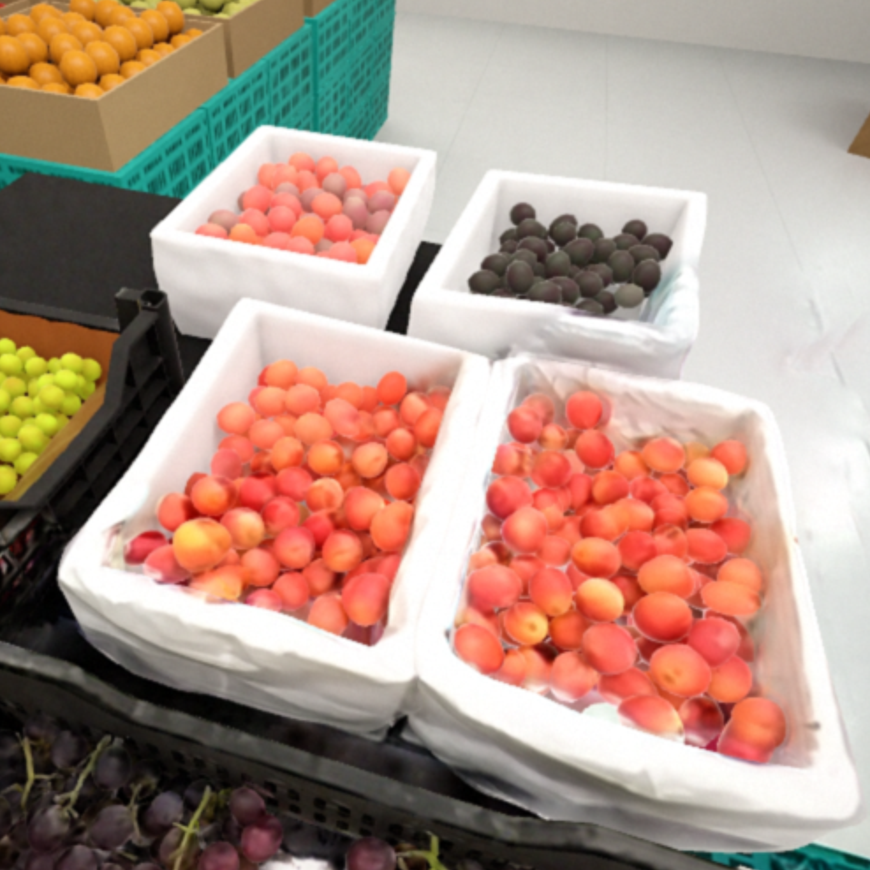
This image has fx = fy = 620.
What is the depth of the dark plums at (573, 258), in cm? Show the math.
Real size ≈ 21.0 cm
Endpoints: (500, 247), (662, 273)
Size in pixels = √((662 − 500)² + (273 − 247)²) = 164 px
Depth = focal length × real size ÷ size in pixels = 620 × 21.0 ÷ 164 = 79.4 cm
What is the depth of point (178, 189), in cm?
144.3
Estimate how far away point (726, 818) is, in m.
0.388
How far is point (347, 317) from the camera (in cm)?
73.1
